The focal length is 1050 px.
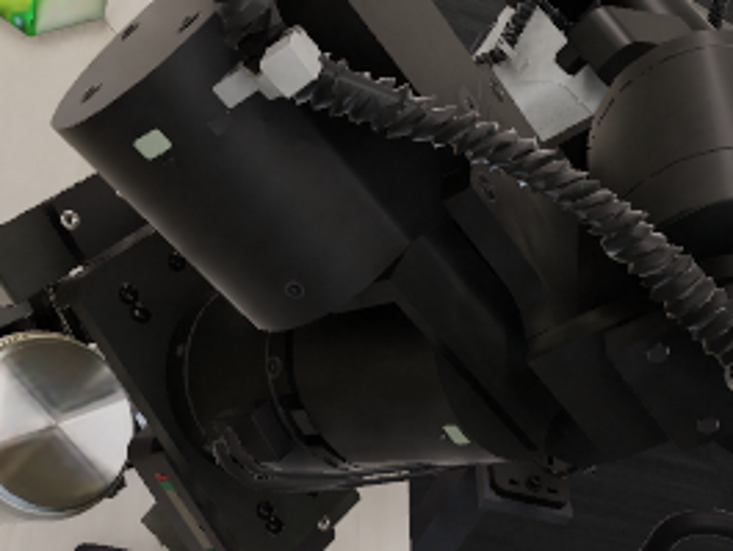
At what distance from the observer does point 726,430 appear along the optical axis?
200 millimetres

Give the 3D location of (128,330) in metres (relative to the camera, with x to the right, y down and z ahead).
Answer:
(-0.064, 0.016, 0.295)

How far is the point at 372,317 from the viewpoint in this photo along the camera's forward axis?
0.241 meters

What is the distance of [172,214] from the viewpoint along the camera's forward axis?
213 mm

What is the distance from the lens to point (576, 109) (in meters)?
0.580

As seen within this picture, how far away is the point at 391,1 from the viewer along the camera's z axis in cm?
20.7

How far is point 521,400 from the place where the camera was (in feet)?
0.778

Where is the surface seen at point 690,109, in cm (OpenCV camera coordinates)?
(6.5, -3.3, 21.3)

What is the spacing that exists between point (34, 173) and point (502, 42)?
0.512 meters

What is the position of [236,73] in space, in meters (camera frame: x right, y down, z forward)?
(-0.022, -0.035, 0.195)

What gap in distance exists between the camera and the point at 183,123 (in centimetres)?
19.9

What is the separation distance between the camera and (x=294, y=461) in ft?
0.917

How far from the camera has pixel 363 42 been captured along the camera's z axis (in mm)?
195
